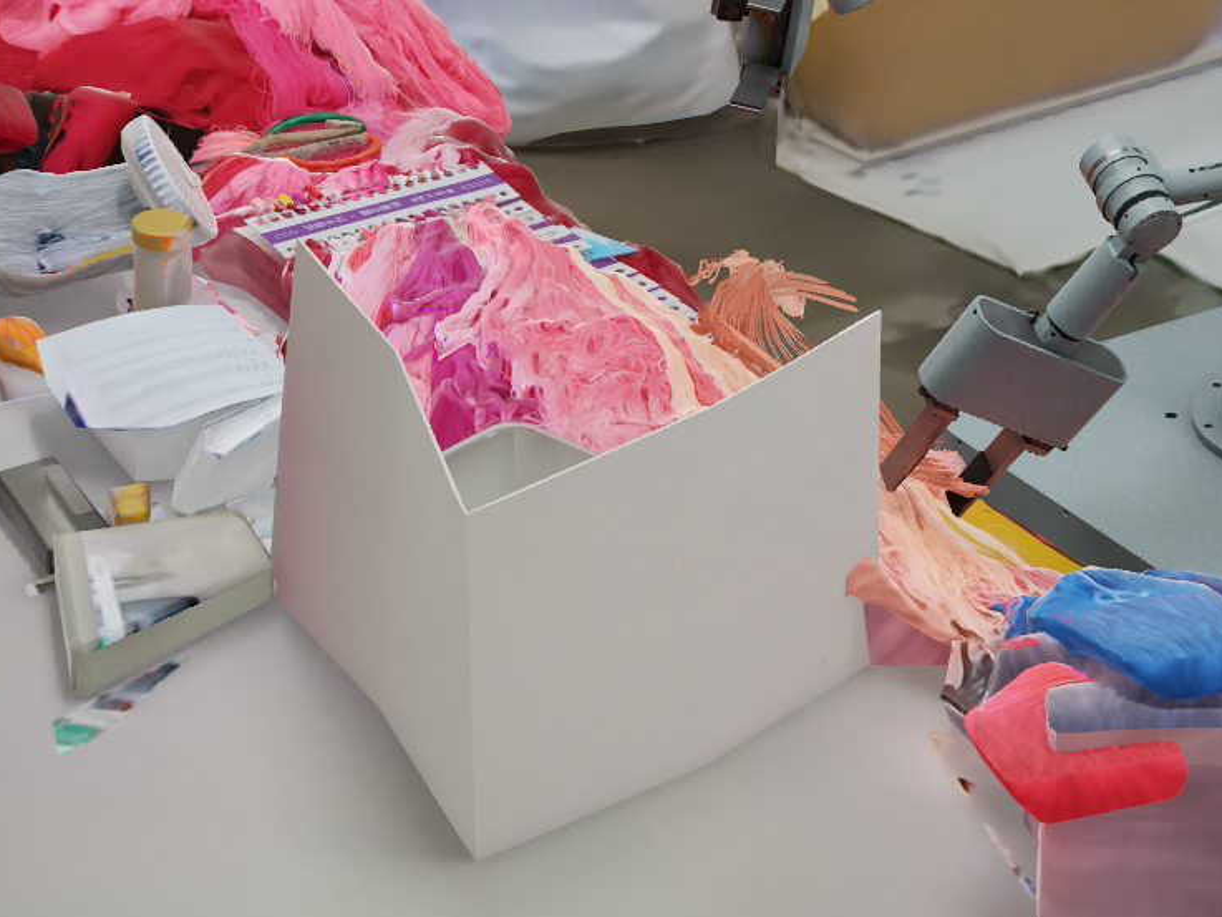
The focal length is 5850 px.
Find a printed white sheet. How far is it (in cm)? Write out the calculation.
Position in the image: (178, 368)
Edge pixels: (53, 393), (261, 341)
Apparent span = √((261 - 53)² + (393 - 341)²) = 214 px
True span ≈ 19.0 cm
Depth = focal length · true span / apparent span = 5850 · 19.0 / 214 = 519.4 cm
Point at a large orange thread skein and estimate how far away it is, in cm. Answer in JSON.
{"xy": [737, 297], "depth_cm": 513.9}
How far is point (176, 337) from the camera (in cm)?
509.3
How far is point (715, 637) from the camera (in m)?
4.606
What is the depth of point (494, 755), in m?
4.475
